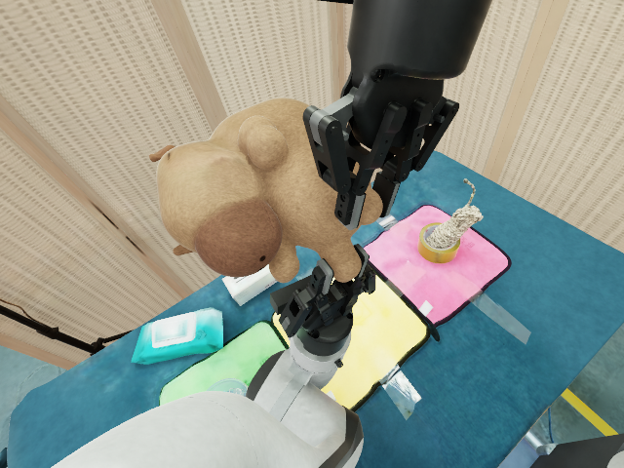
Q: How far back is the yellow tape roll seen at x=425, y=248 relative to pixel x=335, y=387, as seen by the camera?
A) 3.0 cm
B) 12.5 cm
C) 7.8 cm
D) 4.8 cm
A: B)
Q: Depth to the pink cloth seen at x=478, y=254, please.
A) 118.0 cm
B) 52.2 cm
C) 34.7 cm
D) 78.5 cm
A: D)
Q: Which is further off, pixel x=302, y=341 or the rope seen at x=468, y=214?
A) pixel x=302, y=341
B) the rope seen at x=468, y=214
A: B)
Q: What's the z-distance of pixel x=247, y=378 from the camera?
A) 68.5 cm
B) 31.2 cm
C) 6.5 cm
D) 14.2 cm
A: A)
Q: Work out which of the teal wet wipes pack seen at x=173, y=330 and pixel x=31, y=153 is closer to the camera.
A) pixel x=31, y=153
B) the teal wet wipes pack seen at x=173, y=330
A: B)
